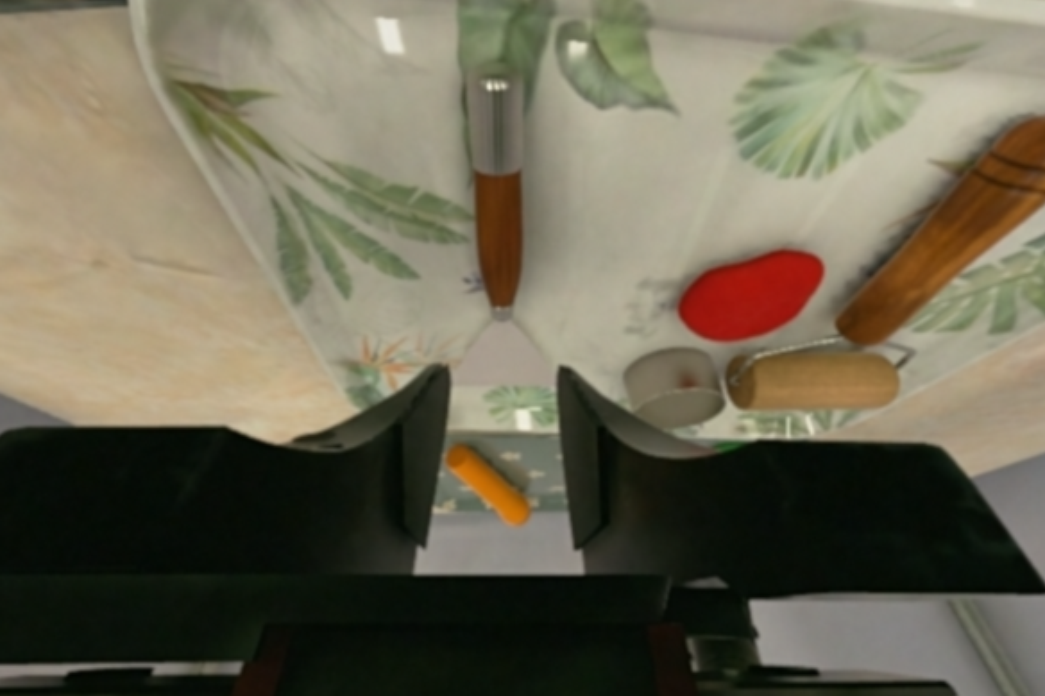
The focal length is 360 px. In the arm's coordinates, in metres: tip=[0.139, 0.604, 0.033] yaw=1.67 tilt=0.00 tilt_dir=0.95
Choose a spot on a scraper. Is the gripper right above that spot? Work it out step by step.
Scraper: pixel (500, 113)
Going straight down, the gripper lands at: (508, 265)
Gap right in the picture: about -0.003 m
Gap up in the picture: about 0.067 m
Picture right, in the arm's axes = (cos(yaw), sin(yaw)) = (cos(1.67), sin(1.67)) = (-0.099, 0.995)
Picture up, in the arm's axes = (-sin(yaw), cos(yaw)) = (-0.995, -0.099)
Move = gap right * picture right + gap up * picture up = -0.003 * (-0.099, 0.995) + 0.067 * (-0.995, -0.099) = (-0.066, -0.010) m
Target = tip + move = (0.139, 0.604) + (-0.066, -0.010) = (0.073, 0.594) m
Distance to move = sqrt((-0.066)^2 + (-0.010)^2) = 0.067 m
Lined up (within 0.02 m)? 0.067 >= 0.02, so no
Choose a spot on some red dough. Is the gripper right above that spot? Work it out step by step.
Red dough: pixel (754, 285)
Going straight down, the gripper lands at: (508, 265)
Gap right in the picture: about 0.129 m
Gap up in the picture: about -0.008 m
Picture right, in the arm's axes = (cos(yaw), sin(yaw)) = (cos(1.67), sin(1.67)) = (-0.099, 0.995)
Picture up, in the arm's axes = (-sin(yaw), cos(yaw)) = (-0.995, -0.099)
Move = gap right * picture right + gap up * picture up = 0.129 * (-0.099, 0.995) + (-0.008) * (-0.995, -0.099) = (-0.005, 0.129) m
Target = tip + move = (0.139, 0.604) + (-0.005, 0.129) = (0.134, 0.733) m
Distance to move = sqrt((-0.005)^2 + 0.129^2) = 0.129 m
Lined up (within 0.02 m)? 0.129 >= 0.02, so no
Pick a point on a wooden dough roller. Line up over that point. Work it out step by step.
Wooden dough roller: pixel (983, 197)
Going straight down, the gripper lands at: (508, 265)
Gap right in the picture: about 0.196 m
Gap up in the picture: about 0.044 m
Picture right, in the arm's axes = (cos(yaw), sin(yaw)) = (cos(1.67), sin(1.67)) = (-0.099, 0.995)
Picture up, in the arm's axes = (-sin(yaw), cos(yaw)) = (-0.995, -0.099)
Move = gap right * picture right + gap up * picture up = 0.196 * (-0.099, 0.995) + 0.044 * (-0.995, -0.099) = (-0.063, 0.191) m
Target = tip + move = (0.139, 0.604) + (-0.063, 0.191) = (0.076, 0.795) m
Distance to move = sqrt((-0.063)^2 + 0.191^2) = 0.201 m
Lined up before moving (within 0.02 m)? 0.201 >= 0.02, so no
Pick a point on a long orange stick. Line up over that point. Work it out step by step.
Long orange stick: pixel (475, 471)
Going straight down, the gripper lands at: (508, 265)
Gap right in the picture: about -0.033 m
Gap up in the picture: about -0.294 m
Picture right, in the arm's axes = (cos(yaw), sin(yaw)) = (cos(1.67), sin(1.67)) = (-0.099, 0.995)
Picture up, in the arm's axes = (-sin(yaw), cos(yaw)) = (-0.995, -0.099)
Move = gap right * picture right + gap up * picture up = -0.033 * (-0.099, 0.995) + (-0.294) * (-0.995, -0.099) = (0.296, -0.004) m
Target = tip + move = (0.139, 0.604) + (0.296, -0.004) = (0.435, 0.600) m
Distance to move = sqrt(0.296^2 + (-0.004)^2) = 0.296 m
Lined up before moving (within 0.02 m)? 0.296 >= 0.02, so no
